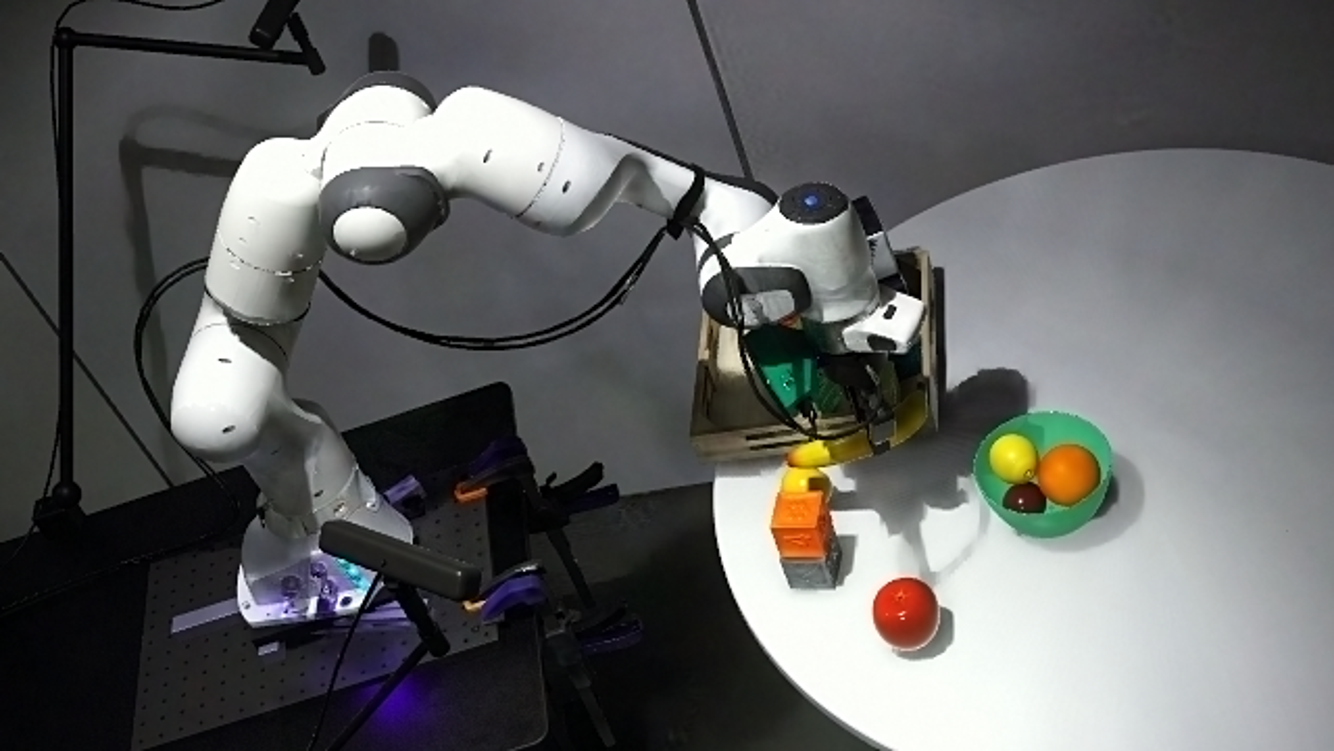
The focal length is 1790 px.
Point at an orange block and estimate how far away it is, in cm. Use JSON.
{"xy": [793, 530], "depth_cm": 200.3}
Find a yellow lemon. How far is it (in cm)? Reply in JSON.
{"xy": [1009, 464], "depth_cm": 199.7}
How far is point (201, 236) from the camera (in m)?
2.914
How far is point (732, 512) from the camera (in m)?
2.181
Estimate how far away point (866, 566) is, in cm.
206.4
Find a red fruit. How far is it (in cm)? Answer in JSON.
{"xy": [897, 616], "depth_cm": 191.2}
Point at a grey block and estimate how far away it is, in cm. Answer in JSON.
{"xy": [791, 566], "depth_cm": 204.2}
